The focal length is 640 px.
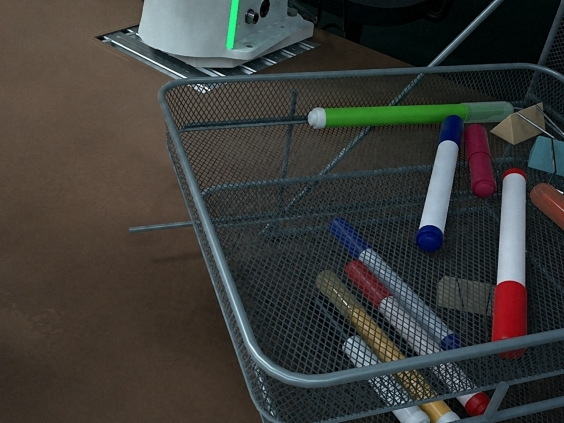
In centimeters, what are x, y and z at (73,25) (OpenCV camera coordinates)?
(-27.5, -24.6, 84.1)

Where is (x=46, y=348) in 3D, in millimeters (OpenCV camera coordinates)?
(-155, 90, 419)

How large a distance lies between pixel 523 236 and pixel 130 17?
2.252ft

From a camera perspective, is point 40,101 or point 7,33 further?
point 7,33

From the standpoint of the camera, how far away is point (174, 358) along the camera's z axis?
42.4 cm

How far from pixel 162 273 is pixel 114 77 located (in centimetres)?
33.5

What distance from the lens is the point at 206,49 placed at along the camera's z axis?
748 mm

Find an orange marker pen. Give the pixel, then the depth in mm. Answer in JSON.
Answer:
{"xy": [552, 203], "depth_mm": 389}

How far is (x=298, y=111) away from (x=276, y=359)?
0.356 meters

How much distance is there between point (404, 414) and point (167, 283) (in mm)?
202

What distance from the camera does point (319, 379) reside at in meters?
0.234

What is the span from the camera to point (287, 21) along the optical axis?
84.4 cm

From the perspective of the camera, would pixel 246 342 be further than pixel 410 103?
No

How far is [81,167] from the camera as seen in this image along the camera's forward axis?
58.6 cm

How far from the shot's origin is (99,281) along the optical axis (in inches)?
18.60

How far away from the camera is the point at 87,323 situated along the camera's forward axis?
0.439 metres

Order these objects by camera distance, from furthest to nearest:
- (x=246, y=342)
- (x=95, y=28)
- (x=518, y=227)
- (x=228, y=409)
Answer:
(x=95, y=28)
(x=228, y=409)
(x=518, y=227)
(x=246, y=342)

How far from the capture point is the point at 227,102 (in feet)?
2.351

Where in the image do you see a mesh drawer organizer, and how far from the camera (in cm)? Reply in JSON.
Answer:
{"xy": [556, 336], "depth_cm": 26.6}
